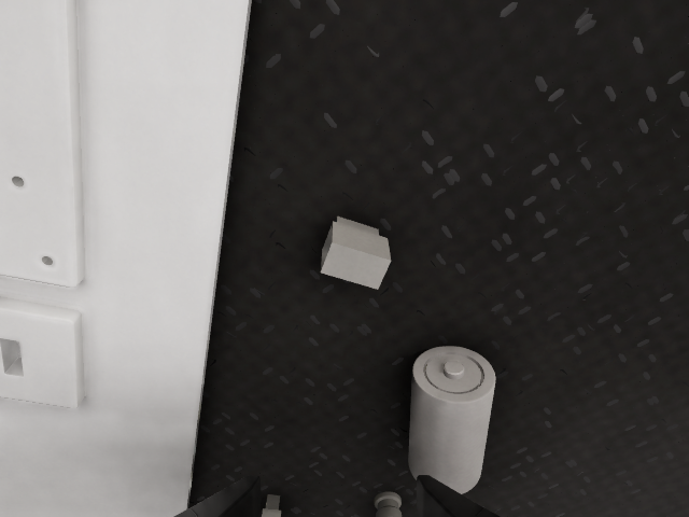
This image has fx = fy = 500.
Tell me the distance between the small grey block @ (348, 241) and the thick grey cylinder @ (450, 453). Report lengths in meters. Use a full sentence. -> The distance of the small grey block @ (348, 241) from the thick grey cylinder @ (450, 453) is about 0.102 m.
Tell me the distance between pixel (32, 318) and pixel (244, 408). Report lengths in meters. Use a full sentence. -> The distance of pixel (32, 318) from pixel (244, 408) is about 0.099 m.
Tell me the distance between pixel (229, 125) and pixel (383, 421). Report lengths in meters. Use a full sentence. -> The distance of pixel (229, 125) from pixel (383, 421) is about 0.156 m.
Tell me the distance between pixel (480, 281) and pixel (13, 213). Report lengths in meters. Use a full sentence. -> The distance of pixel (480, 281) from pixel (13, 213) is about 0.172 m.
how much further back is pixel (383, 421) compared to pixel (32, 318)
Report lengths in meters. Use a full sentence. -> The front-to-back separation from pixel (32, 318) back to pixel (383, 421) is 0.049 m.
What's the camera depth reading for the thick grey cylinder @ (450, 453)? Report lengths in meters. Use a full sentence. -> The camera is separated from the thick grey cylinder @ (450, 453) by 0.206 m.
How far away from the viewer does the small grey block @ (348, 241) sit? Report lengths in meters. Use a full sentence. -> The small grey block @ (348, 241) is at a depth of 0.169 m.
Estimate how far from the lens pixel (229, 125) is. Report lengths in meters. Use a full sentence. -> In camera coordinates, pixel (229, 125) has a depth of 0.165 m.
